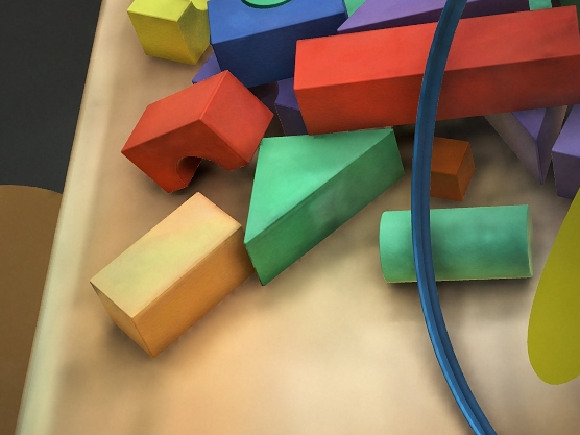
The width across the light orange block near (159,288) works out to 2.1 in.
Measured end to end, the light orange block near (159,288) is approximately 3.3 in.
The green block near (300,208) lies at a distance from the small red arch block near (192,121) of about 2.9 in.
